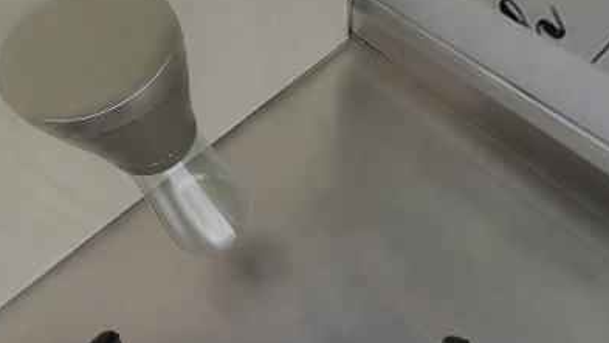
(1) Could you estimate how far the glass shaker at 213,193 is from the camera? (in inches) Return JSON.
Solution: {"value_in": 8.7}
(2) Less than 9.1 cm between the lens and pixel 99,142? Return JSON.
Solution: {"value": false}
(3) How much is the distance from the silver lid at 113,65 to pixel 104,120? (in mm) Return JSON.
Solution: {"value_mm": 18}
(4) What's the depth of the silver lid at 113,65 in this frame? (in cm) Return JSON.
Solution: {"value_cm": 12.3}
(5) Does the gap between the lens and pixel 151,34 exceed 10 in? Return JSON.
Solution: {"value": false}
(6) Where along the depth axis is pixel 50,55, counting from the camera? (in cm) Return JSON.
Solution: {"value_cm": 12.6}
